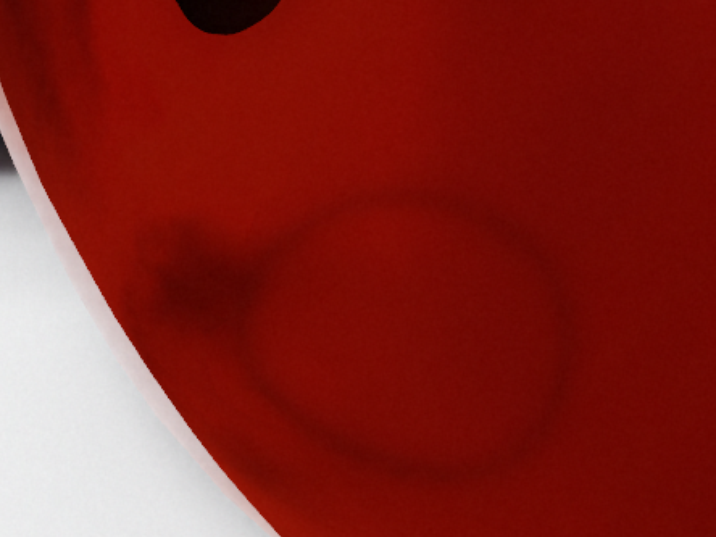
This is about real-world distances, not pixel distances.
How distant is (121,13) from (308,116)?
0.03 meters

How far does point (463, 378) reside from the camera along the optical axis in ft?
0.17

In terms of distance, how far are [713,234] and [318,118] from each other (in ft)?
0.15

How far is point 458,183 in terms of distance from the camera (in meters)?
0.06

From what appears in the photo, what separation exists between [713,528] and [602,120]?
0.139ft

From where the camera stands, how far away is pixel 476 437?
0.159ft

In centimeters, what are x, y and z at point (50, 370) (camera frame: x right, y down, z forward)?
(-2.5, 0.8, 5.3)

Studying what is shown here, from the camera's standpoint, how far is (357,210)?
0.06 m

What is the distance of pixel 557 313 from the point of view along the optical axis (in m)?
0.06

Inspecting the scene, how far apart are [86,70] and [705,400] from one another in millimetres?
53

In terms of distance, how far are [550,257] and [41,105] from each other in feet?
0.17

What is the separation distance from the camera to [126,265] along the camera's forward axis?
0.04 metres

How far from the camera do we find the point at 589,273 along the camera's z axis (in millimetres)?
56

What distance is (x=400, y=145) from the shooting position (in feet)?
0.21

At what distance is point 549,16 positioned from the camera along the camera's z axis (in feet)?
0.17

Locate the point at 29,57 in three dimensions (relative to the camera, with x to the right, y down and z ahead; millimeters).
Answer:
(-16, -11, 29)

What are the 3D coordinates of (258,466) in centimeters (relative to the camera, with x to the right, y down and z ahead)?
(-0.6, 1.3, 4.0)
